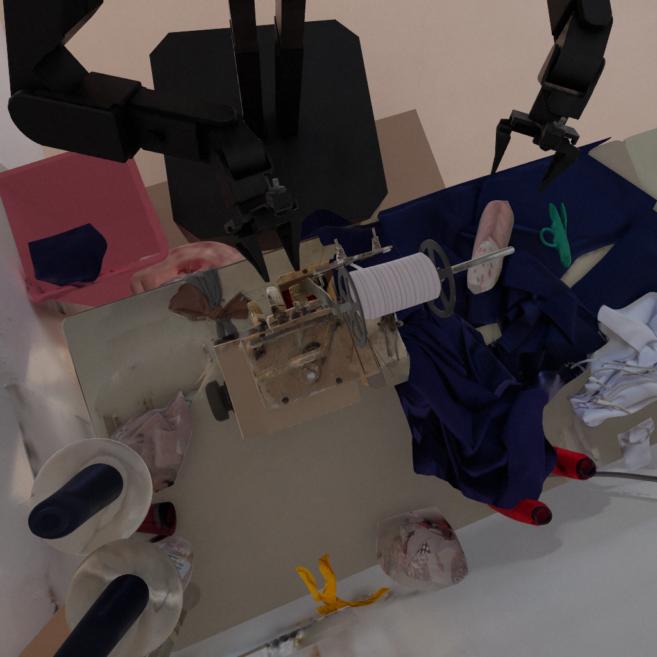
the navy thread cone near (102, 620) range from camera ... 42.6 cm
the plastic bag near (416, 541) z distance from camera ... 68.9 cm
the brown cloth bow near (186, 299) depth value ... 77.0 cm
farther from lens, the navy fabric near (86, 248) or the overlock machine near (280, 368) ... the navy fabric
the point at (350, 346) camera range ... 59.4 cm
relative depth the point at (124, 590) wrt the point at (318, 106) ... -86.3 cm
